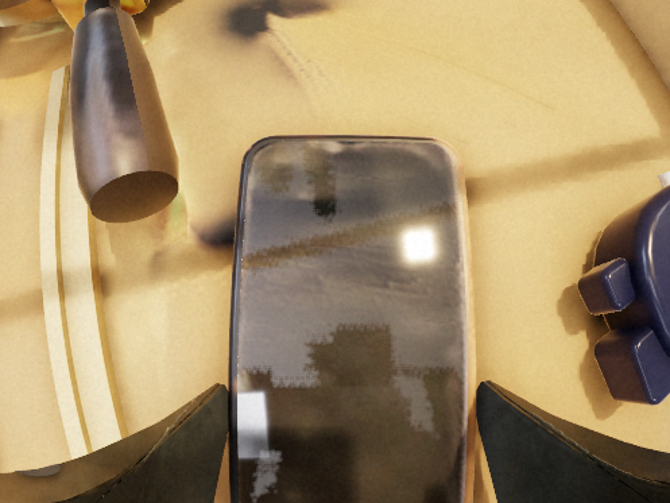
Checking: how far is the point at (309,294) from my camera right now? Somewhere near 12.9 centimetres.
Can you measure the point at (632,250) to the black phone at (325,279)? Best guess: 10.6 centimetres.
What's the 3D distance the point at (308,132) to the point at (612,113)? Approximately 14.9 centimetres.
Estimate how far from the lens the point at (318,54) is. Maybe 16.4 centimetres.
